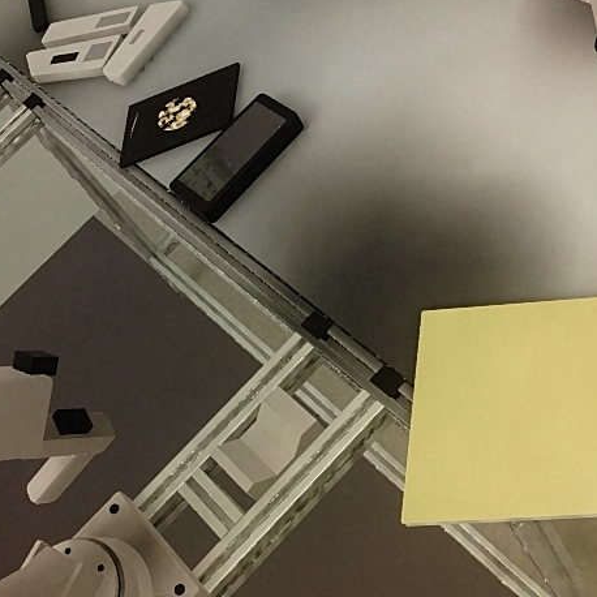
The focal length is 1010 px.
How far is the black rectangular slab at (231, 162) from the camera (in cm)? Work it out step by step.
True span ≈ 15.9 cm
Edges: (187, 207), (287, 107)
Apparent span = √((287 − 187)² + (207 − 107)²) = 141 px
Distance from the camera = focal length × true span / apparent span = 1010 × 15.9 / 141 = 113.9 cm
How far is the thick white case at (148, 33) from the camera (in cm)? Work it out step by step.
True span ≈ 14.1 cm
Edges: (109, 80), (176, 0)
Apparent span = √((176 − 109)² + (80 − 0)²) = 104 px
Distance from the camera = focal length × true span / apparent span = 1010 × 14.1 / 104 = 136.9 cm
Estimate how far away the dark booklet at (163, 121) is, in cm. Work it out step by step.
True span ≈ 15.3 cm
Edges: (123, 138), (235, 93)
Apparent span = √((235 − 123)² + (138 − 93)²) = 121 px
Distance from the camera = focal length × true span / apparent span = 1010 × 15.3 / 121 = 127.7 cm
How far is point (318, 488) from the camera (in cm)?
90.5
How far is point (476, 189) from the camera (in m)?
0.984
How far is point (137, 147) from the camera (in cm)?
121.9
